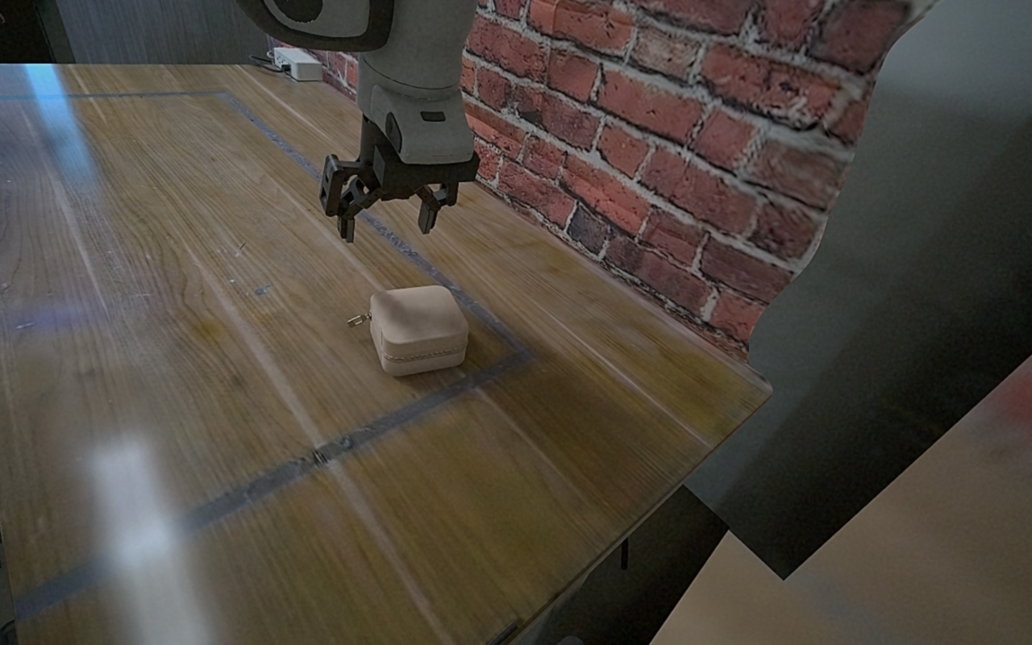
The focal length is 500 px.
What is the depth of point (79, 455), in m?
0.42
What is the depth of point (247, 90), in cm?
118.2
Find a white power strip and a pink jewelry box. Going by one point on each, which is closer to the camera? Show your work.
White power strip: pixel (305, 70), depth ≈ 129.2 cm
Pink jewelry box: pixel (410, 330), depth ≈ 54.4 cm
Comparison: 54.4 < 129.2
Closer to the camera: pink jewelry box
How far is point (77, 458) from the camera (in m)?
0.42
